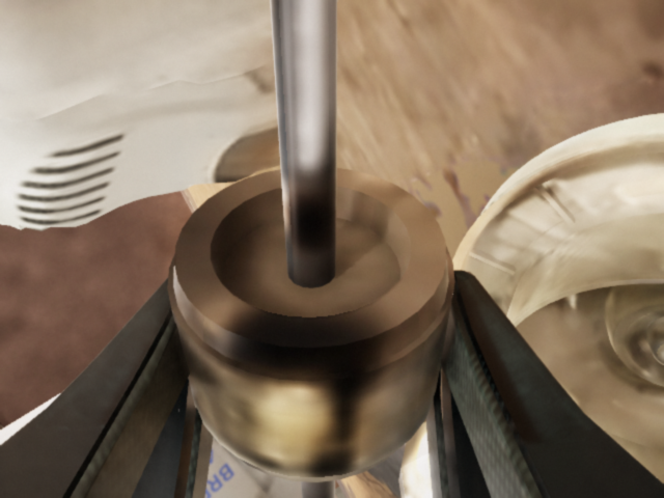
Farther one, the spot at pixel column 653, row 360 or the metal rotor @ column 286, row 292?
A: the spot at pixel column 653, row 360
B: the metal rotor @ column 286, row 292
A: the spot at pixel column 653, row 360
Now find how far the metal rotor @ column 286, row 292 is from the spot at pixel column 120, row 139.
A: 5.0 inches
B: 12.9 inches
C: 3.1 inches
D: 8.1 inches
D: 8.1 inches
distance from camera to the spot at pixel column 175, row 282?
A: 3.2 inches
B: 6.7 inches
C: 1.5 inches
A: 3.2 inches
Does the spot at pixel column 191, row 460 sit beyond the 1 inch mark from the camera?
A: Yes
B: No
A: Yes
Tell me the distance from the viewpoint to the spot at pixel column 310, row 478.
A: 3.5 inches
B: 5.5 inches
C: 8.5 inches
A: 3.5 inches
distance from camera to the spot at pixel column 120, row 139?
A: 4.8 inches
B: 10.5 inches
B: 10.5 inches
From the viewpoint of this shot, is the spot at pixel column 66, row 92 under 4.2 inches away?
A: No
B: Yes
A: No
How far into the scene is the spot at pixel column 199, row 168, counting from the camera?
A: 8.3 inches
B: 12.0 inches
B: 12.0 inches
